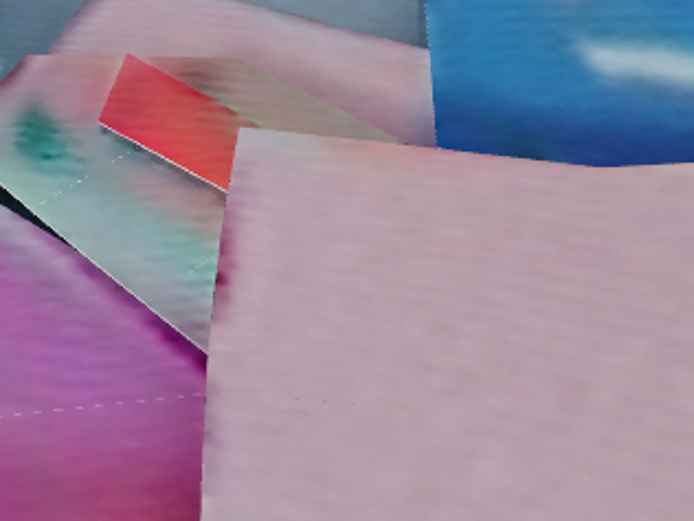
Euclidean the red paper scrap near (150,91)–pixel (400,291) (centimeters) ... 7
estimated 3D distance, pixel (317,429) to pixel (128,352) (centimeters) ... 4
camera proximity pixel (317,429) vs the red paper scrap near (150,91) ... pixel (317,429)
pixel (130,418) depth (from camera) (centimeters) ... 21
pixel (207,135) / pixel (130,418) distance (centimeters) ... 6
